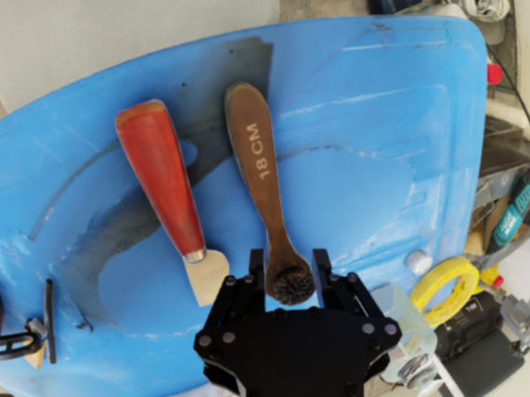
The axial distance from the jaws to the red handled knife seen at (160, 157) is 0.2 inches.
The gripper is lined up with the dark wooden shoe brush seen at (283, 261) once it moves 0.0 inches left and 1.1 inches down.
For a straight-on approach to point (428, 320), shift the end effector 7.5 inches right and 6.7 inches down.
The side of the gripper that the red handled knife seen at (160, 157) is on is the left.
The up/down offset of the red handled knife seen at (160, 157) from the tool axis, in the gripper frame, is 2.6 inches up.
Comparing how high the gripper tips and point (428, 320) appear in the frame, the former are higher.
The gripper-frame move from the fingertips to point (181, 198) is 2.5 inches left, 1.5 inches up and 0.4 inches forward.
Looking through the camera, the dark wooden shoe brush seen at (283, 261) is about 9.0 inches away.
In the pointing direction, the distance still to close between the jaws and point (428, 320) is 2.6 inches.
